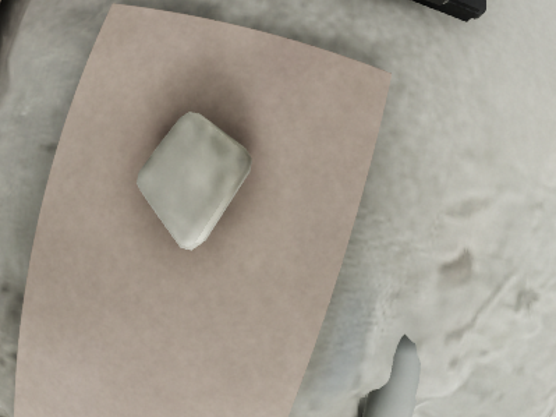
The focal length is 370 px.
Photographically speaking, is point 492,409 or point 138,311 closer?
point 138,311

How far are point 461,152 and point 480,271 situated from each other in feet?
0.148

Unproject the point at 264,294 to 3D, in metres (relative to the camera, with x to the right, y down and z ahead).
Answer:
(-0.004, 0.026, 0.110)

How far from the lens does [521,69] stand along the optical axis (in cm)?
12.4

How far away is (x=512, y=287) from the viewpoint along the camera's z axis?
0.123m

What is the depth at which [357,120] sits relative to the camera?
0.369ft

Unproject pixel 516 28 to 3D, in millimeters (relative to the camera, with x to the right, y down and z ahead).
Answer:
(102, -78, 125)

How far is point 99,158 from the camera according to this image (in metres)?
0.107

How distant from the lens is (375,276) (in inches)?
4.68

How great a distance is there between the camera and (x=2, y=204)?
0.361ft

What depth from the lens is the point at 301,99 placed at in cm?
11.1

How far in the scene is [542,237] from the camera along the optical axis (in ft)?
0.407

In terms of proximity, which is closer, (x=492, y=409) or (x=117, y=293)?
(x=117, y=293)

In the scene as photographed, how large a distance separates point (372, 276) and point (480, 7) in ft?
0.351

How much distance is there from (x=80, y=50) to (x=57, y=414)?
5.18 inches

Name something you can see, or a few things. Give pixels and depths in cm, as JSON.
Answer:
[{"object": "pale pebble", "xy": [194, 152], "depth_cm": 9.2}]

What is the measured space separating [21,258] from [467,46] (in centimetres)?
18.3
